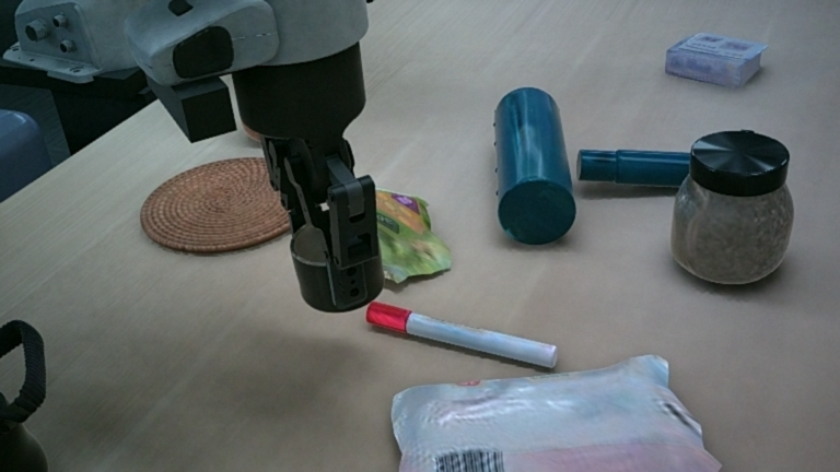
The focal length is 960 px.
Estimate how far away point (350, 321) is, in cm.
71.7
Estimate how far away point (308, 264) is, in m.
0.605
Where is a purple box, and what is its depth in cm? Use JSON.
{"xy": [726, 57], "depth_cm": 100.4}
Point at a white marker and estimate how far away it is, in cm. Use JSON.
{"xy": [478, 341], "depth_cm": 66.8}
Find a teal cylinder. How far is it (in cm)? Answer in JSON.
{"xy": [536, 146], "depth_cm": 79.3}
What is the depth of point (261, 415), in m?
0.638
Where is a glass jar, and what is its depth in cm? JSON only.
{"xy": [712, 245], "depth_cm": 69.3}
